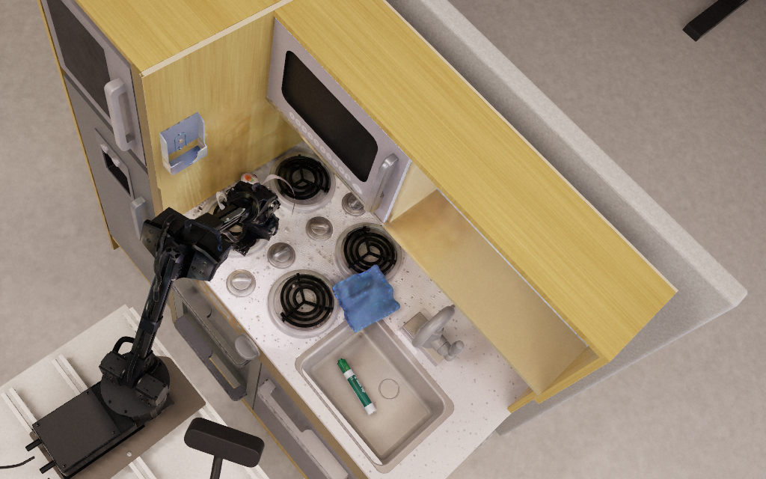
Not the length, the width: how wide is the blue cloth?

Approximately 0.10 m.

Estimate how far from the lens the tap spout is.

I'd estimate 1.19 m.

Work out how far the blue cloth is from the camera's viewpoint.

1.37 m or so.

Range to the cabinet door at (x=269, y=397)?

The depth is 1.40 m.

